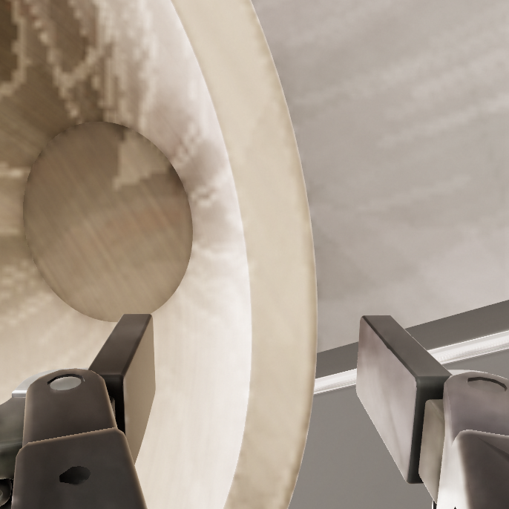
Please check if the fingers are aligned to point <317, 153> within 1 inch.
No.
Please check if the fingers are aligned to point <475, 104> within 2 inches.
No.
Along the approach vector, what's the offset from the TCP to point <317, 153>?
137 millimeters.
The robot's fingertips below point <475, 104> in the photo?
Yes.
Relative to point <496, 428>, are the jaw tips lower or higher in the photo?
Higher.
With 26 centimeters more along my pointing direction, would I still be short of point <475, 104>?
No.
